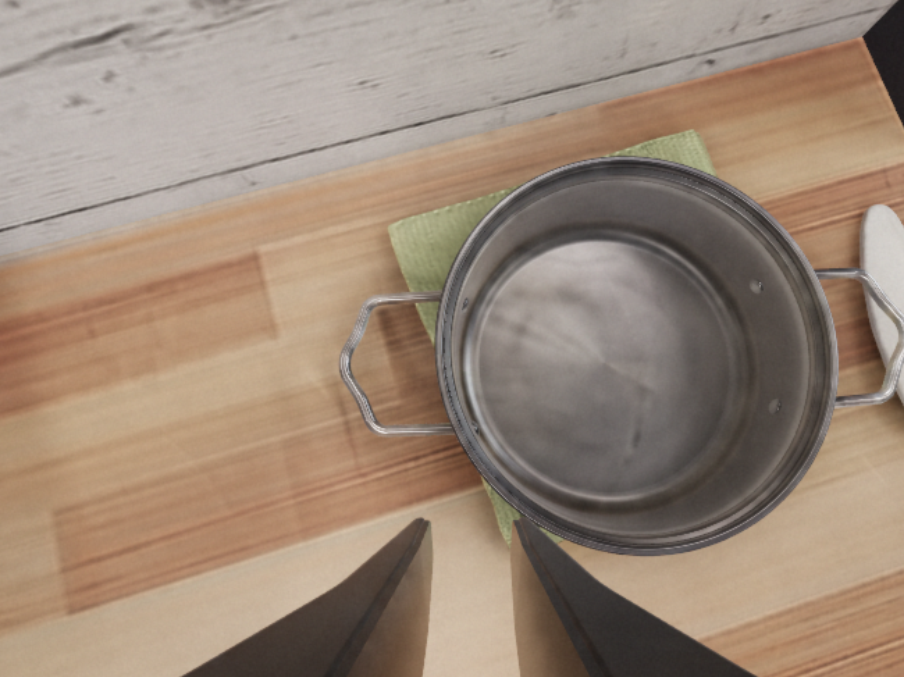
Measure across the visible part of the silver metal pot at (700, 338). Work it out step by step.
Actual span ≈ 10.0 cm
Edges: (456, 255), (816, 457)
Span in pixels = √((816 - 456)² + (457 - 255)²) = 413 px
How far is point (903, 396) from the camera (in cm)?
16.3
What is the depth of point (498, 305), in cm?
16.4
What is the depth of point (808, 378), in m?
0.137
